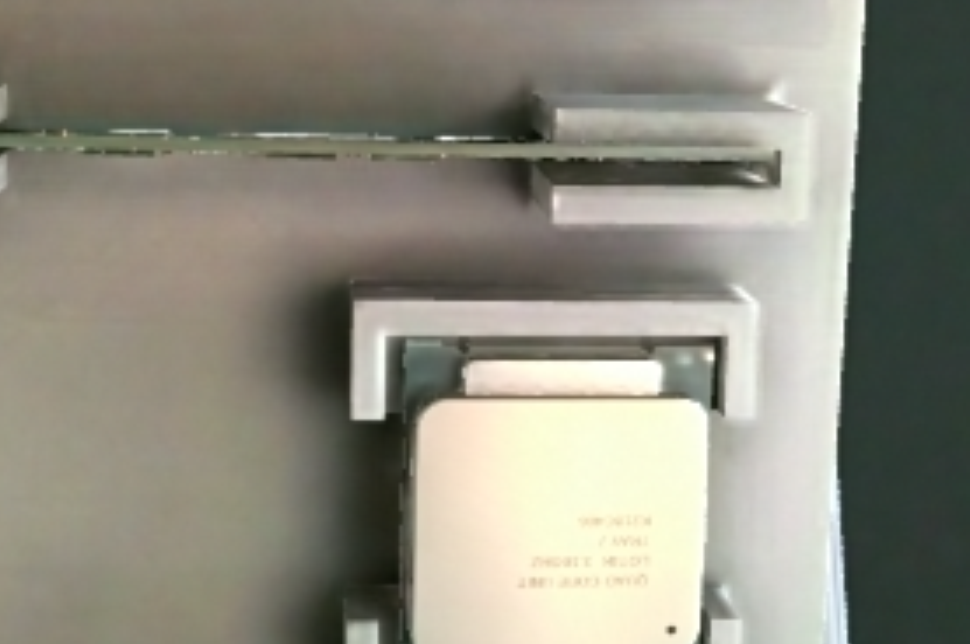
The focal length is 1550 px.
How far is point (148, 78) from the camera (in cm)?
22.4
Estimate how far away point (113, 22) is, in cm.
22.2
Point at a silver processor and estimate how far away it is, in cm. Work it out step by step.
Position in the image: (586, 596)
Edge pixels: (403, 518), (703, 518)
Size in the image = 703 - 403 = 300 px
Actual size ≈ 4.3 cm
Distance = focal length * actual size / size in the image = 1550 * 4.3 / 300 = 22.2 cm
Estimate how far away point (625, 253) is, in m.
0.233
